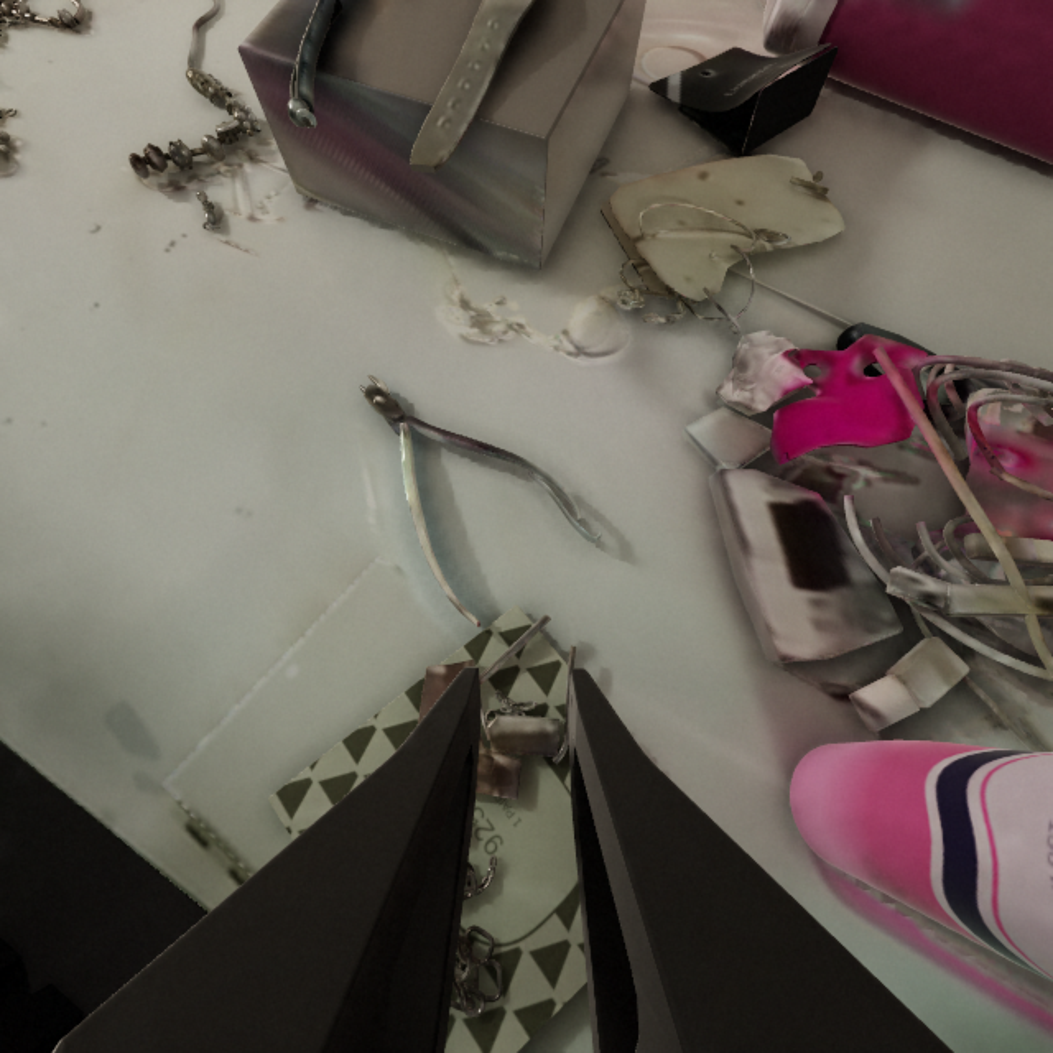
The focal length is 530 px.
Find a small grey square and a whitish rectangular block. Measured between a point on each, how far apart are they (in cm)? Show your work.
Small grey square: at (723, 441), depth ~ 19.5 cm
Whitish rectangular block: at (774, 530), depth ~ 18.1 cm
Difference across the image ~ 3.5 cm
Depth difference = 19.5 - 18.1 = 1.4 cm
Total distance = sqrt(difference across the image**2 + depth difference**2) = sqrt(3.5**2 + 1.4**2) = 3.8 cm
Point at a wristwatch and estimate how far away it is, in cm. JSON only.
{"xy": [487, 50], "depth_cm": 17.9}
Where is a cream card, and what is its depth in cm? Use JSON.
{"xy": [731, 219], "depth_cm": 21.5}
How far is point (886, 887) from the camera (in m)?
0.120
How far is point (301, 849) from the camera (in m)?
0.055
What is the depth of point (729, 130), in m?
0.250
